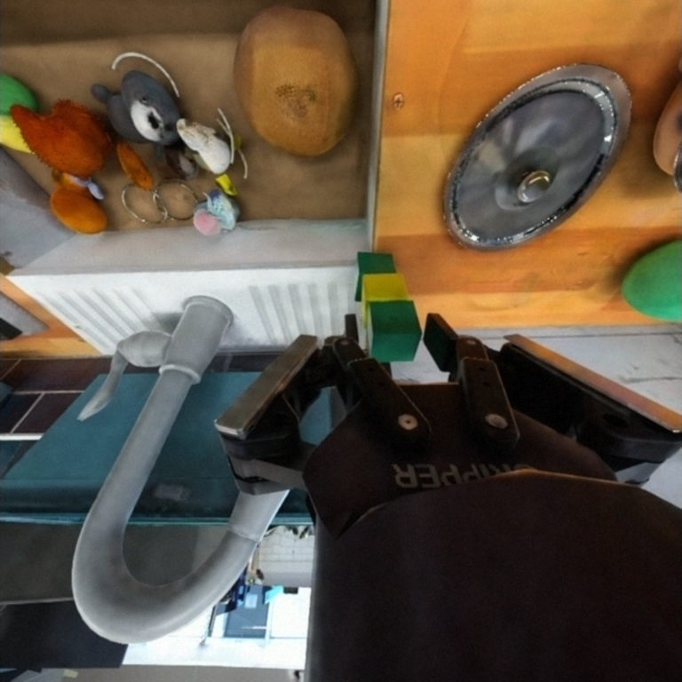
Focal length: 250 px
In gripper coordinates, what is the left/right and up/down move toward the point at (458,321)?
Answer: Right 9.2 cm; down 4.0 cm
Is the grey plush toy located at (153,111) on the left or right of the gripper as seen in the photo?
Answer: Left
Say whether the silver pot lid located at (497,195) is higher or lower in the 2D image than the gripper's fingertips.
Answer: Higher
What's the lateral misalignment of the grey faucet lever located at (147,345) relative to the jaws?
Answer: Left 19.5 cm
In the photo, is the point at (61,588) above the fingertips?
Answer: No
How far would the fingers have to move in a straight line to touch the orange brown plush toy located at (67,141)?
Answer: 26.3 cm
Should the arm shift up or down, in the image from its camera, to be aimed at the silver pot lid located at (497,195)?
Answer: Up
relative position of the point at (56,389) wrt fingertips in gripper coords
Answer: Left 35.3 cm; down 11.2 cm; forward 6.2 cm
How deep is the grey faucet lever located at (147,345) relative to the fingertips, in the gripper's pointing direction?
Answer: 2.7 cm
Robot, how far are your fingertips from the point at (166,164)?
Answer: 22.9 cm
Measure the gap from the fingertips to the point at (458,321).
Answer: 13.5 cm
